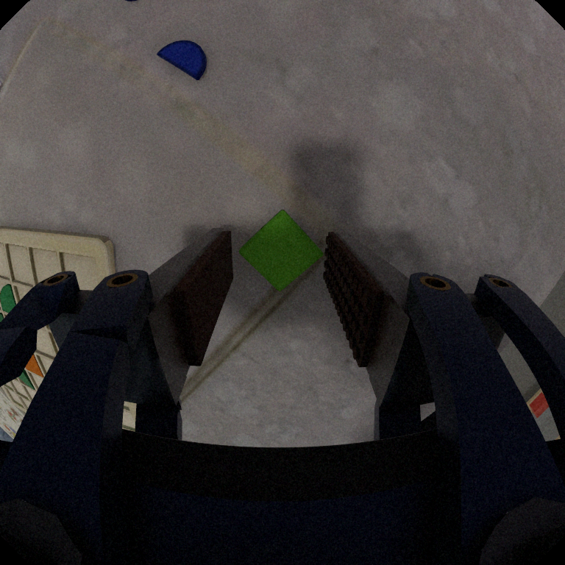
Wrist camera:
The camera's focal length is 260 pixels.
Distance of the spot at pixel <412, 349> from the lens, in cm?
4.0 centimetres.
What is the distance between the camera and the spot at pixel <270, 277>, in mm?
113 millimetres.
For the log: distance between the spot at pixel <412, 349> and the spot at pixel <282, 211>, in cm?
7.6 centimetres.
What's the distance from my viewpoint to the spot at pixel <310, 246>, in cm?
10.7 centimetres.
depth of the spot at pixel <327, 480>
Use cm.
1.6 centimetres.
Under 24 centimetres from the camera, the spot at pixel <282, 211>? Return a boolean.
True
